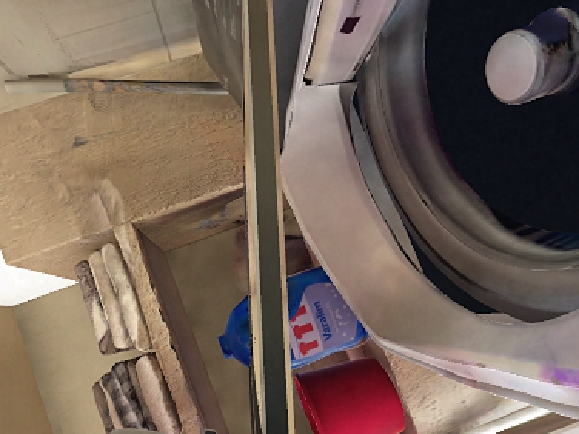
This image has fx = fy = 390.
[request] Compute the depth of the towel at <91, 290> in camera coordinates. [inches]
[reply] 27.1 in
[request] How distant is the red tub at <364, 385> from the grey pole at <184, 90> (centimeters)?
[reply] 65.2 cm
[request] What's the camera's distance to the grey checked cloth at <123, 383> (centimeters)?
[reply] 64.8 cm
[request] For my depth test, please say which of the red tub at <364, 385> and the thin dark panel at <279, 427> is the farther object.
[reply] the red tub
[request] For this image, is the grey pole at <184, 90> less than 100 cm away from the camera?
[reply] yes
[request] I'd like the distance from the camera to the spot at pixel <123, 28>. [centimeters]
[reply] 69.8 cm
